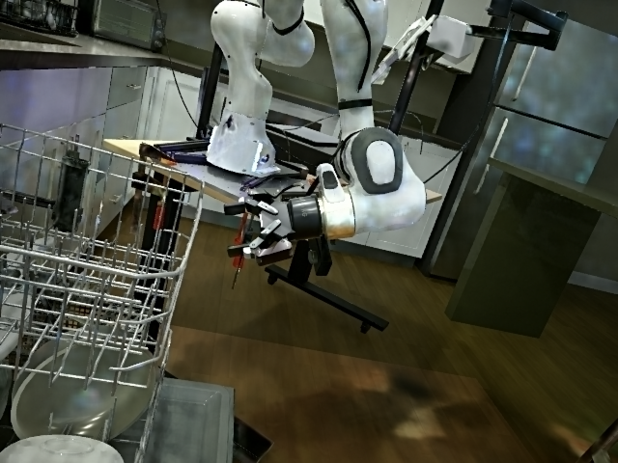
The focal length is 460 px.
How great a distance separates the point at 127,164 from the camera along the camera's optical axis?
92.97 inches

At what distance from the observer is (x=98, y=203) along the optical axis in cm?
196.8

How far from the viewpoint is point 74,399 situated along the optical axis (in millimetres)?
941

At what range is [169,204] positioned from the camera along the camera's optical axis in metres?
1.223

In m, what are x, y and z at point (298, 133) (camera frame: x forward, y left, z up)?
(1.716, 0.038, 0.365)

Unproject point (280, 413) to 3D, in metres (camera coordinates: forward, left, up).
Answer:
(1.507, 0.093, -0.596)

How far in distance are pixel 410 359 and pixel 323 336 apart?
411 millimetres

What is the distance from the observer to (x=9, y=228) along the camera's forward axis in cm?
116.1

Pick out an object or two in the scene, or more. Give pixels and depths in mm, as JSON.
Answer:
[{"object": "drawer", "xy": [128, 81], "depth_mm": 1995}, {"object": "corner door", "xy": [150, 76], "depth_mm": 2390}, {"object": "dishwasher rack", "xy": [64, 220], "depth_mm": 973}]

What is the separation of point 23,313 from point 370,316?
1755 millimetres

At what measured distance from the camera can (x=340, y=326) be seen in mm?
2173

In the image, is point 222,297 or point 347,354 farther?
point 222,297

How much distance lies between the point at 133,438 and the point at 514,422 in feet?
4.876

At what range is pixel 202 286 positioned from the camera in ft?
7.083

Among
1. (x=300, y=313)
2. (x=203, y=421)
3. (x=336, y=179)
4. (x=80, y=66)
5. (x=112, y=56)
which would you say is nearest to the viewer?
(x=336, y=179)

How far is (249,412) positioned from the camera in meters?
1.471

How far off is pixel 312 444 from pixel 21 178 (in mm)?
1109

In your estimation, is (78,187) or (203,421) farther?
(203,421)
